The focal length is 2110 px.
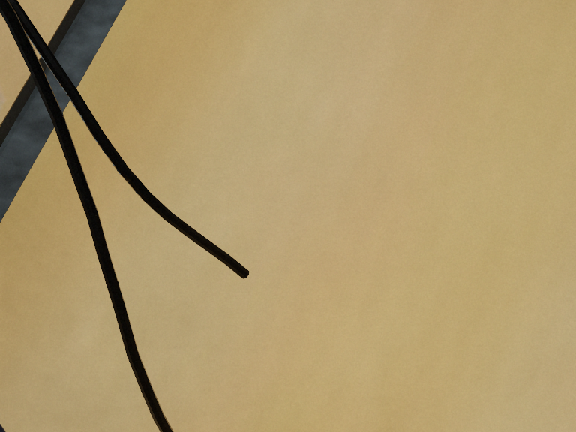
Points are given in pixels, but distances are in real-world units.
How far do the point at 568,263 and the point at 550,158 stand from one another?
7.4 cm

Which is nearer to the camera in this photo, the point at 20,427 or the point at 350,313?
the point at 20,427

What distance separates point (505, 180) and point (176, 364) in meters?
0.196

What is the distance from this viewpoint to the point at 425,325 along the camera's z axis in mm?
899

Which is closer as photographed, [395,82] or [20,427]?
[20,427]

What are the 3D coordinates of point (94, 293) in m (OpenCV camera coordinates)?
(-0.083, 0.033, 0.902)

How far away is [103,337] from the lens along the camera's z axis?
2.894 ft

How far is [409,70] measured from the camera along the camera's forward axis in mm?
1037

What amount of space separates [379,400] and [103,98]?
0.232 m

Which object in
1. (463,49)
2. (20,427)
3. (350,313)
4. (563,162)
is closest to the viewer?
(20,427)

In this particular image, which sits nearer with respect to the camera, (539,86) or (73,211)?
(73,211)

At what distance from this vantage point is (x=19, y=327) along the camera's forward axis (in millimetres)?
884

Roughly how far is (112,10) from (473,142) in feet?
0.655

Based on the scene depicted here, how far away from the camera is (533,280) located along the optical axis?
92.4 cm

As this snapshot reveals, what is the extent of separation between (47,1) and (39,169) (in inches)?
5.25

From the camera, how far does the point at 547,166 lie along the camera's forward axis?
3.233ft

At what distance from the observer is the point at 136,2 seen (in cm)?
106.9

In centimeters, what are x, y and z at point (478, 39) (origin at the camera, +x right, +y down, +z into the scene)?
(9.5, -8.9, 106.1)

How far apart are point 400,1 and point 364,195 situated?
159mm

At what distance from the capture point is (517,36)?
1064 millimetres

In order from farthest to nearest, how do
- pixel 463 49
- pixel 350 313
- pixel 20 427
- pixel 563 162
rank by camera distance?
pixel 463 49 → pixel 563 162 → pixel 350 313 → pixel 20 427

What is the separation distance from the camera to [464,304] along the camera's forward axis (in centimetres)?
91.0

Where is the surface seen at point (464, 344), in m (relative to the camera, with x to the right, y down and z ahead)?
(0.074, 0.054, 0.891)
